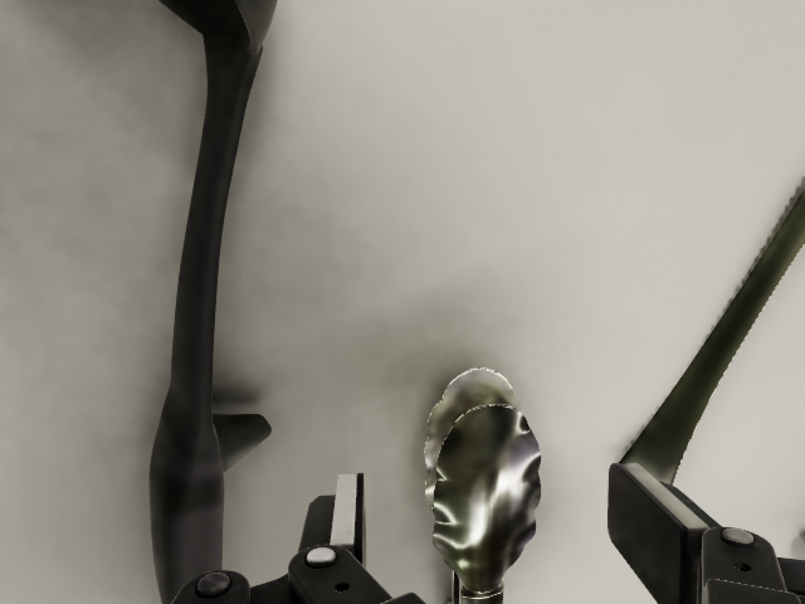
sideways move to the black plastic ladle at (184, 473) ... 8.7 centimetres to the left
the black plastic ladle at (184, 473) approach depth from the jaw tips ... 1.9 centimetres
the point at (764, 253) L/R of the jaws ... Right
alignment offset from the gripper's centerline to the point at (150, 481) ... 10.4 centimetres to the left; 1.0 centimetres down
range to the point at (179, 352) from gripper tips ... 9.6 centimetres
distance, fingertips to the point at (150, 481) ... 11.1 centimetres
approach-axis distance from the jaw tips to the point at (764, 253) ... 3.7 centimetres
